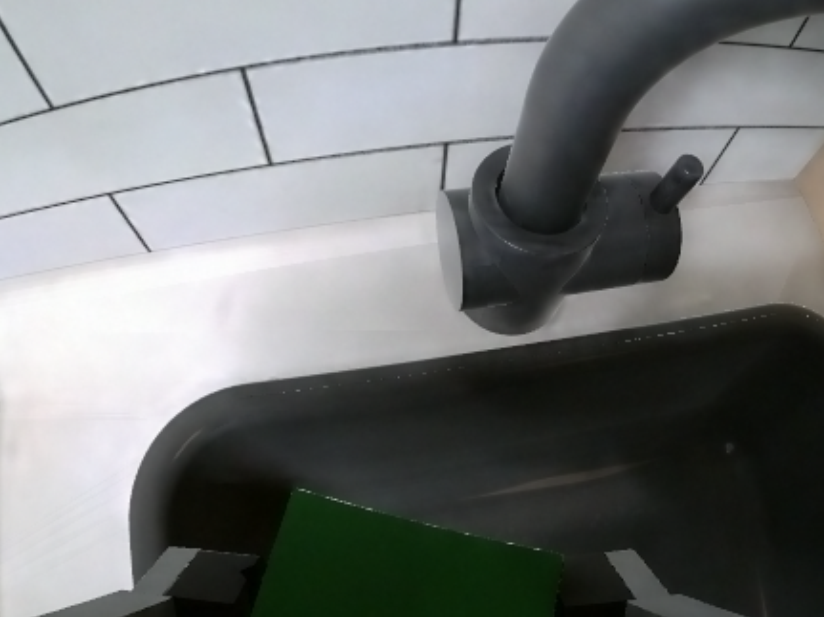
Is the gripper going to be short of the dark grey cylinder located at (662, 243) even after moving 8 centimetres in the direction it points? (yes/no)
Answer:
No.
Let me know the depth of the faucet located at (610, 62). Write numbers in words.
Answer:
Nine centimetres.
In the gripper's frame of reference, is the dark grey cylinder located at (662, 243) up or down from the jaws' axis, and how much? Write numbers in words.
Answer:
Six centimetres up.
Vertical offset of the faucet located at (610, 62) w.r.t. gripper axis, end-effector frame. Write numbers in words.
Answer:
Eight centimetres up.
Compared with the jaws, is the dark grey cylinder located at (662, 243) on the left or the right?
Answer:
Right.
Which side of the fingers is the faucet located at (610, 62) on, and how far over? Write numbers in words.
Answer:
Three centimetres right.
